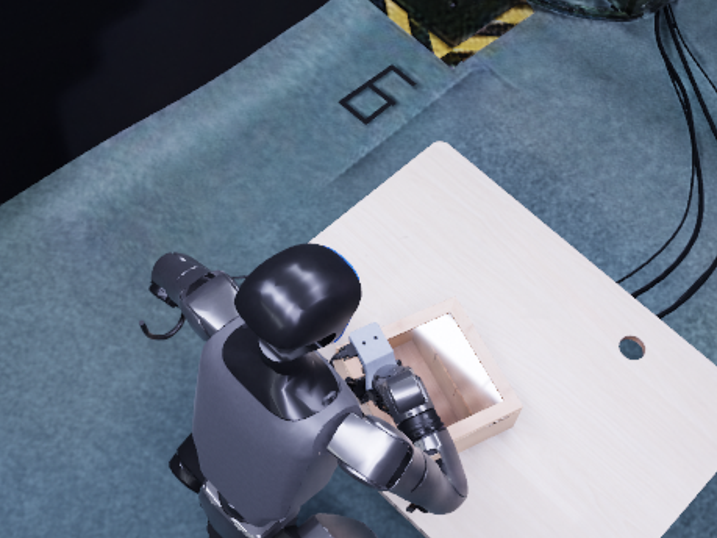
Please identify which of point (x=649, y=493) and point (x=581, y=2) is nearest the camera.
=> point (x=649, y=493)
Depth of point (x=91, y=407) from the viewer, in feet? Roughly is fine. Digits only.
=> 8
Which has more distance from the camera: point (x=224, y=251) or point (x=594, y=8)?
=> point (x=594, y=8)
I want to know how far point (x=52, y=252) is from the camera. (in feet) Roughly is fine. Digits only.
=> 9
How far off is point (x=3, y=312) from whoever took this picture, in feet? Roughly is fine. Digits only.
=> 9
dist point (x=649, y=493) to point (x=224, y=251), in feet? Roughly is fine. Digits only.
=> 4
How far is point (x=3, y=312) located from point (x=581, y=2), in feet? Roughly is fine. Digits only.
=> 6
